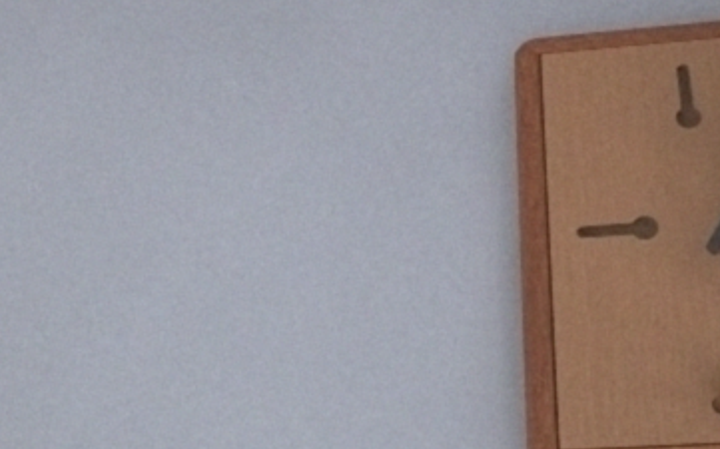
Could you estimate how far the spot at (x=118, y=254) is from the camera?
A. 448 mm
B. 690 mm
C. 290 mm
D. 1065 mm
A.
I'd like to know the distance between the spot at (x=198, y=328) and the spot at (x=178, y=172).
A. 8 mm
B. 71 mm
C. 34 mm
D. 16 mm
B.
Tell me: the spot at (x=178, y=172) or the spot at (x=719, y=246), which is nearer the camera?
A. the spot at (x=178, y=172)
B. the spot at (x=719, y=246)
B.
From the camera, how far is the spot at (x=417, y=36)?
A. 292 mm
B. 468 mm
B.
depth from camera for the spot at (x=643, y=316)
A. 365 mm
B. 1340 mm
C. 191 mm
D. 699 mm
A.
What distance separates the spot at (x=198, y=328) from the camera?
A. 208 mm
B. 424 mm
B.
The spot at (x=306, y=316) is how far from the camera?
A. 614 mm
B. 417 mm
B.
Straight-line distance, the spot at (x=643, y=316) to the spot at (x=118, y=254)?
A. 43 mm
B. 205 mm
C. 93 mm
B.
